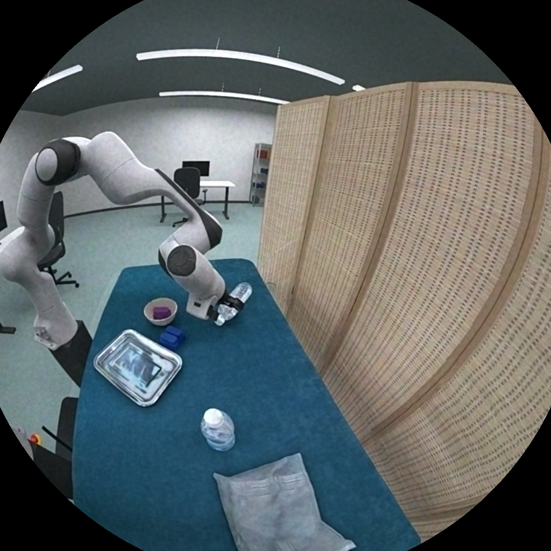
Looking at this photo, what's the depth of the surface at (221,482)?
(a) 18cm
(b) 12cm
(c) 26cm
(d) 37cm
c

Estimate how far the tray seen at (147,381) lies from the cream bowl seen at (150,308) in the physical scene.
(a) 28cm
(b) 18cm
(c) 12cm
a

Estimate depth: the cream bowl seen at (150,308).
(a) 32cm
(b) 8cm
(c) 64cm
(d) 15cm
c

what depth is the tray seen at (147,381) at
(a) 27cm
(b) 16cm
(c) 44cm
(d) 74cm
c

